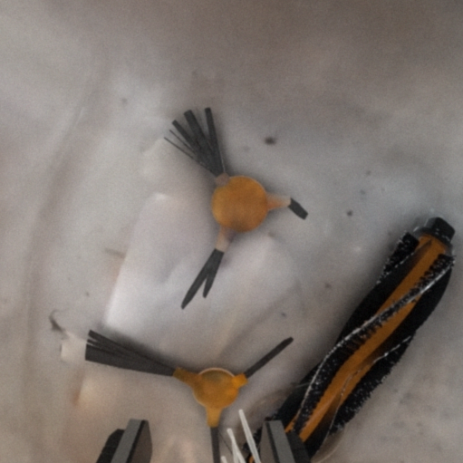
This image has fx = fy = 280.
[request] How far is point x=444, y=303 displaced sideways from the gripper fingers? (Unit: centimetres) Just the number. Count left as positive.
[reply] -14
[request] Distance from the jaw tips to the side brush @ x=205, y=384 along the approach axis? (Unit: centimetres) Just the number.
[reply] 5
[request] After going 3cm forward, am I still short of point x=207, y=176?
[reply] yes
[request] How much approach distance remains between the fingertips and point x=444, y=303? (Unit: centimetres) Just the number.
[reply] 3
